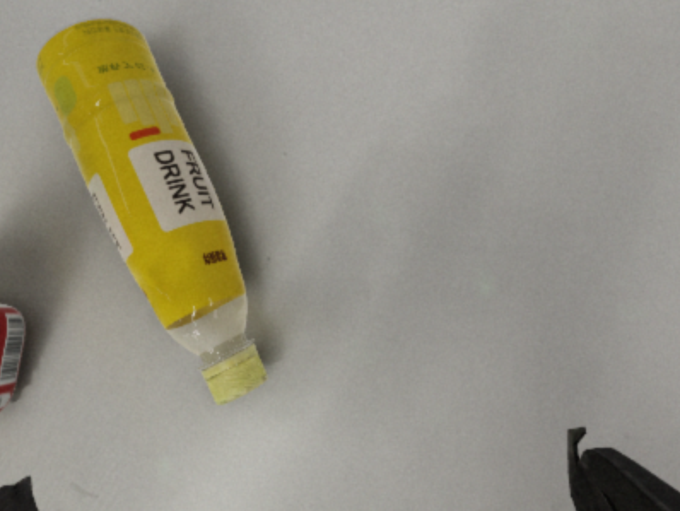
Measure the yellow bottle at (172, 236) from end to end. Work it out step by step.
Real span: about 20.1 cm
Edge pixels: (75, 22), (232, 367)
Span in the image = sqrt((232 - 75)^2 + (367 - 22)^2) = 379 px
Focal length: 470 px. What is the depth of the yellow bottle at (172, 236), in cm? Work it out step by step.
Distance from the camera = focal length * real span / span in the image = 470 * 20.1 / 379 = 24.9 cm
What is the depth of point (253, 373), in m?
0.24
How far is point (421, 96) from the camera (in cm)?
30.2
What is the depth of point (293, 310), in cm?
27.7
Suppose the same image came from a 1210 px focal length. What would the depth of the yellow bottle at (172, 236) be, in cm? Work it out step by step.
Distance from the camera = focal length * real span / span in the image = 1210 * 20.1 / 379 = 64.2 cm
